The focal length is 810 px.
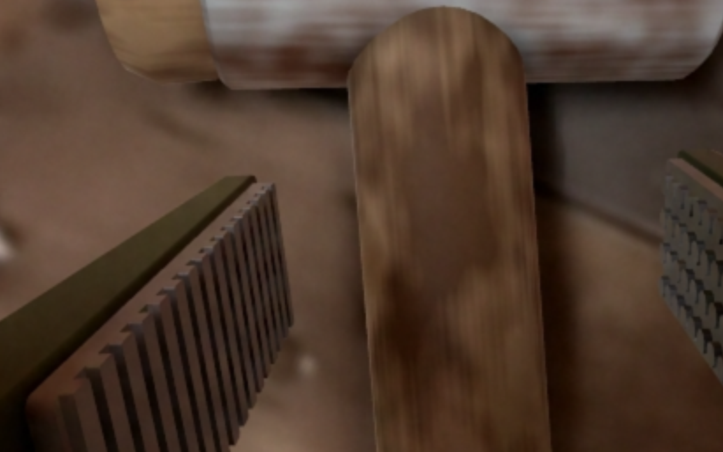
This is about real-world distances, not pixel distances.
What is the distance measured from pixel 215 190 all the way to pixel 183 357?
0.123 feet

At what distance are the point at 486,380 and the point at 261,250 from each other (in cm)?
4.1

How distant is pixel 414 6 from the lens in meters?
0.134

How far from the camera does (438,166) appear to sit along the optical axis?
130 millimetres

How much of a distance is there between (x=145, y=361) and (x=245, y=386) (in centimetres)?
2.9

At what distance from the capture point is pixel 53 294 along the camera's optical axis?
0.246 ft

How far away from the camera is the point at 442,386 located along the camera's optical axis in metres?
0.124

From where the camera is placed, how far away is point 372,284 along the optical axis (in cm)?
13.6

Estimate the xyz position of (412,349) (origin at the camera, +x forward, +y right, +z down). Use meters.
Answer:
(0.127, 0.008, 0.020)

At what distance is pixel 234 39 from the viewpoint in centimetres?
13.8

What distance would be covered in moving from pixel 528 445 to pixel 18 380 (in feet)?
0.286

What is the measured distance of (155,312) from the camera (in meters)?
0.073

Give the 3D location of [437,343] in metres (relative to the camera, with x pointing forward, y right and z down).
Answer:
(0.126, 0.012, 0.018)

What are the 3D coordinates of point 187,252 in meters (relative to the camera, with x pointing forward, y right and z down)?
(0.088, -0.018, 0.003)

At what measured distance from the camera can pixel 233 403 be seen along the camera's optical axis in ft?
0.299

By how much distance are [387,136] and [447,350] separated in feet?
0.119

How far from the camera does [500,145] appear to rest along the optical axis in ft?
0.434
